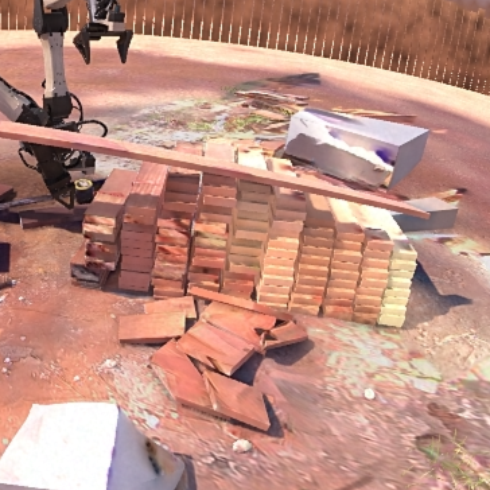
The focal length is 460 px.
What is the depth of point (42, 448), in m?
0.518
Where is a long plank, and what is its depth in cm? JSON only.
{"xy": [189, 162], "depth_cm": 86.2}
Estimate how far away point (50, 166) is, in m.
1.139
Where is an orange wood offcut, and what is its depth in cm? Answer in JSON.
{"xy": [170, 323], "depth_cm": 87.0}
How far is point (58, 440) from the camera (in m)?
0.532
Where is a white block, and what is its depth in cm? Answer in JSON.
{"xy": [66, 478], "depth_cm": 48.1}
